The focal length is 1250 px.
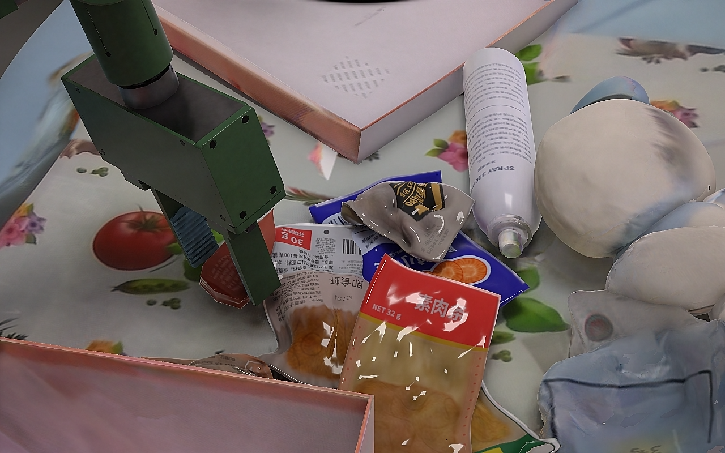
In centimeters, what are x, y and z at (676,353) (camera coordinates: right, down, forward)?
(19.3, 7.8, 76.6)

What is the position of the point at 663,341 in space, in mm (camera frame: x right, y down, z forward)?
(188, 72, 777)

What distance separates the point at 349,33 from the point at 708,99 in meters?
0.324

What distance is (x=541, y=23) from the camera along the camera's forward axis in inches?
43.89

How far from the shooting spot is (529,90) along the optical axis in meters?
1.061

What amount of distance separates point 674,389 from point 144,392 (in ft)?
1.056

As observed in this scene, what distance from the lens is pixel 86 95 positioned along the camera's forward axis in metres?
0.798

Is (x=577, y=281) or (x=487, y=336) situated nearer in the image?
(x=487, y=336)

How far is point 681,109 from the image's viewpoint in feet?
3.385

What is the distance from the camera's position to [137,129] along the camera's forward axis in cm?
76.9

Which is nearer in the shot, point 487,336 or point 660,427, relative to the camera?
point 660,427

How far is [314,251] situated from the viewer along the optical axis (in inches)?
35.34

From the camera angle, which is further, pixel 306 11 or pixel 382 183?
pixel 306 11

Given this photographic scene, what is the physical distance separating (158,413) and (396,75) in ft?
1.522

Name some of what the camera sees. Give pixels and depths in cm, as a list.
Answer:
- white spray can [495,77]: 98.9 cm
- grey snack packet [436,219]: 87.8 cm

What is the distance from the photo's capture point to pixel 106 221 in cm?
95.3

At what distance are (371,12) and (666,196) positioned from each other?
433 mm

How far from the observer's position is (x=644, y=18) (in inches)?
44.02
